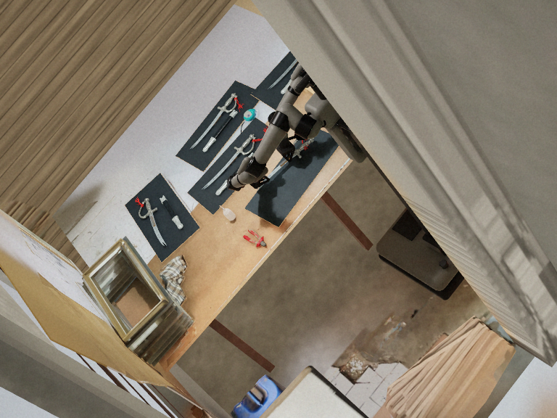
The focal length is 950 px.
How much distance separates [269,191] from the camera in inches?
178.24

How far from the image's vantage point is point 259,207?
4509mm

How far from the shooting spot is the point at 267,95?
488.8 cm

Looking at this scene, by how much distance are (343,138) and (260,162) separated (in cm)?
38.1

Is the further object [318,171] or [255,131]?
[255,131]

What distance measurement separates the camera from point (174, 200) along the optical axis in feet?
15.857

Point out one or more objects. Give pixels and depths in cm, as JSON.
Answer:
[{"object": "plaid cloth", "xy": [178, 264], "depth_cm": 455.4}, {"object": "black board", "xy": [201, 144], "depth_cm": 495.3}]

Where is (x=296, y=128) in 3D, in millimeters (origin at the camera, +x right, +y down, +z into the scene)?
(78, -338, 3990)

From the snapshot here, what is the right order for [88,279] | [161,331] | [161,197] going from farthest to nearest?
[161,197], [88,279], [161,331]

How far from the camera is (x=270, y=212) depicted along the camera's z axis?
14.612 feet

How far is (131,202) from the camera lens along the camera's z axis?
499.2 cm

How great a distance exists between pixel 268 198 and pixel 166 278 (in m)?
0.618

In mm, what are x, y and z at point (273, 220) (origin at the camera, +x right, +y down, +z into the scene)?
(-22, 56, 4416)

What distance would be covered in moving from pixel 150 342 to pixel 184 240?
0.604m

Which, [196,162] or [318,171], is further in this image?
[196,162]

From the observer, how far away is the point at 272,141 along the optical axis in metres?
4.010

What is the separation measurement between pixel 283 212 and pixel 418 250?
0.799 m

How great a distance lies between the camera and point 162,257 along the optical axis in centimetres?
466.1
